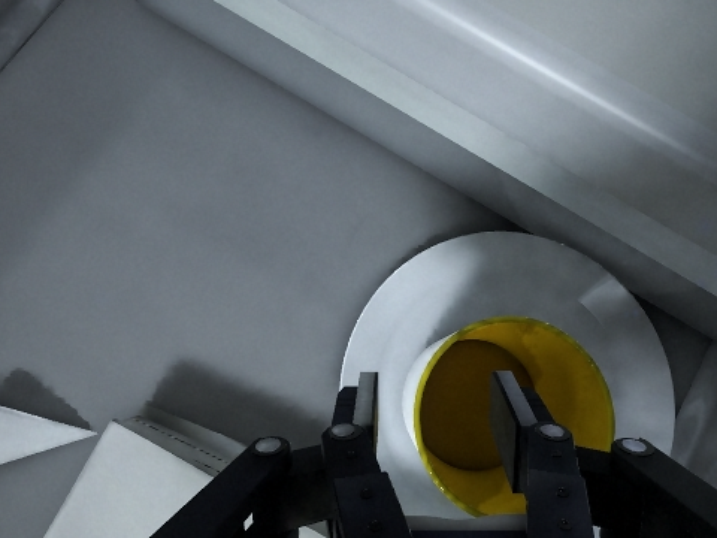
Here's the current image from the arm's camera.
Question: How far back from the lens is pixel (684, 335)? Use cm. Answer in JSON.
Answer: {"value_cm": 30}

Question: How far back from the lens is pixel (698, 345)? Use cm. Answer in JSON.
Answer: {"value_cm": 30}

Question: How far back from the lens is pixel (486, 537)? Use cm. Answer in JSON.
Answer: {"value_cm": 9}

